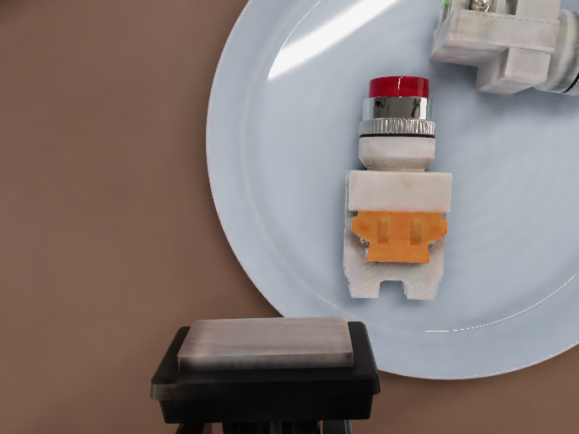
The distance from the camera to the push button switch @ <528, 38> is 19 cm.
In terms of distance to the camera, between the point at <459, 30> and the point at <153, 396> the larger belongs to the point at <459, 30>.
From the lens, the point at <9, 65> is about 24 cm away.
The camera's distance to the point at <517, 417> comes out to 24 cm.
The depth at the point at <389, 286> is 24 cm.
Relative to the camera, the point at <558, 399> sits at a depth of 24 cm.
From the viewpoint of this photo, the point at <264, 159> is 23 cm away.
